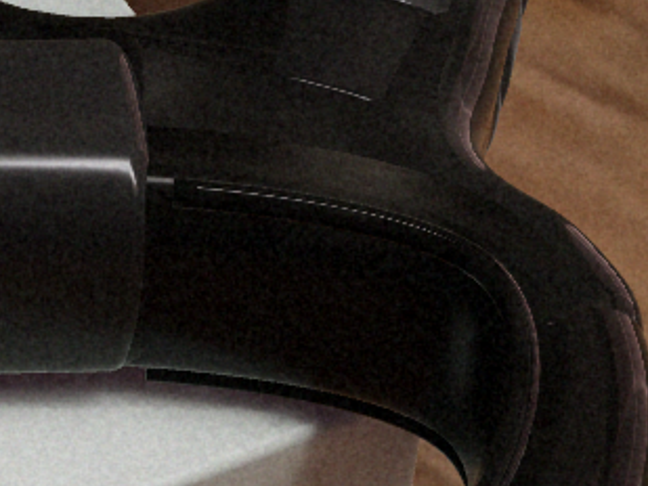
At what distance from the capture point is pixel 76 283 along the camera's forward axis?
12.78 inches

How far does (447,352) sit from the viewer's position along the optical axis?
32.6 centimetres

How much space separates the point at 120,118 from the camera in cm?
32.5

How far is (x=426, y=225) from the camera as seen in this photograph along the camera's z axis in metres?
0.323

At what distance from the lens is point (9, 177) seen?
0.321 metres

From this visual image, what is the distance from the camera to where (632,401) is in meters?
0.315

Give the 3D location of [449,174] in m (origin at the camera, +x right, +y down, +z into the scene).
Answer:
(0.008, -0.004, 0.327)

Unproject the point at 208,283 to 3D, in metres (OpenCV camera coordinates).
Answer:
(-0.008, 0.003, 0.326)

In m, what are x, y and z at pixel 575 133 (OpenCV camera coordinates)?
(0.022, -0.010, 0.432)

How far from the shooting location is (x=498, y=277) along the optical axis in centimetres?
32.0

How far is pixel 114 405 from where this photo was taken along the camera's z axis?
33.4 cm

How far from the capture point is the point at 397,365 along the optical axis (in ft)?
1.079
